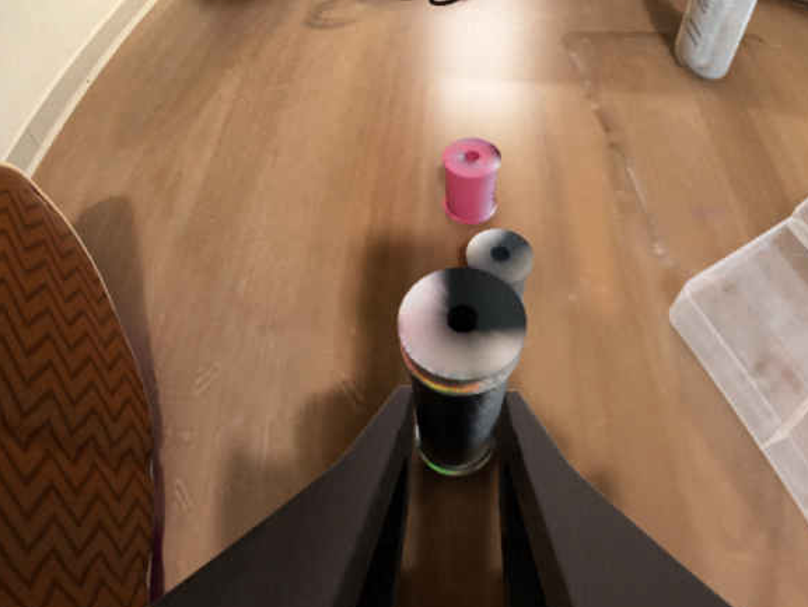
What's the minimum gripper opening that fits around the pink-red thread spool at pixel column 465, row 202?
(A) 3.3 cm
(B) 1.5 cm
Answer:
B
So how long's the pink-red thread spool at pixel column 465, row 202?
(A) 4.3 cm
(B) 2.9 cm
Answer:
B
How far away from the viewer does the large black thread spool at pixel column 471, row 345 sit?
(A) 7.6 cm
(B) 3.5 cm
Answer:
A
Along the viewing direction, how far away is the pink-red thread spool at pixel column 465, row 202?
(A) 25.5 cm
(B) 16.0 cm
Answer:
B
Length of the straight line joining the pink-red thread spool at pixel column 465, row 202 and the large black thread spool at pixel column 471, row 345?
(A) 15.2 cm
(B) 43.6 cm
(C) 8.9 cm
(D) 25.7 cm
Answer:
C
